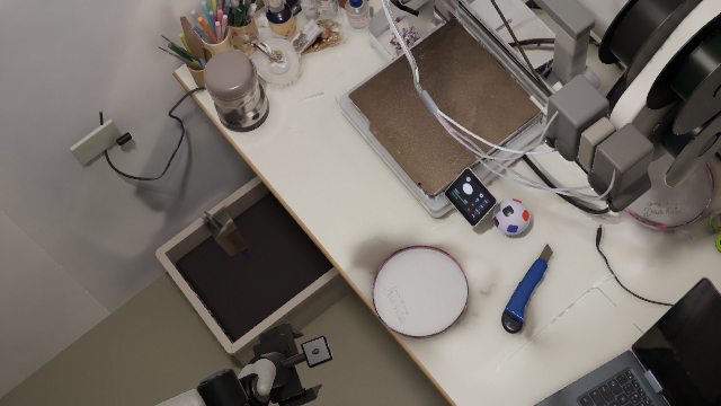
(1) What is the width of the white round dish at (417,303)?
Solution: It measures about 0.17 m.
